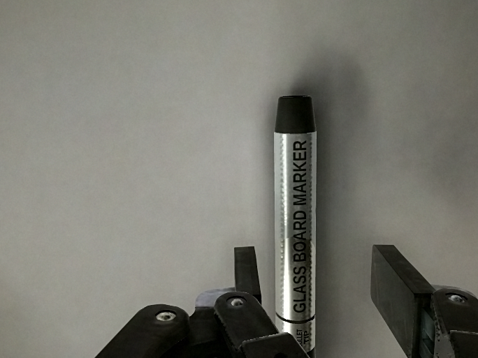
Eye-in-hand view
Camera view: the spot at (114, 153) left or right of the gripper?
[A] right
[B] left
B

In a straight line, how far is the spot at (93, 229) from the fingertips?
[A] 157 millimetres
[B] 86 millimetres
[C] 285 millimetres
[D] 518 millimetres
B

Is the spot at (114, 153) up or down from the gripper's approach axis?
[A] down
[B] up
B

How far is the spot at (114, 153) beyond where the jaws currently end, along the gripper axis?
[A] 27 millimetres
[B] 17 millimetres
B

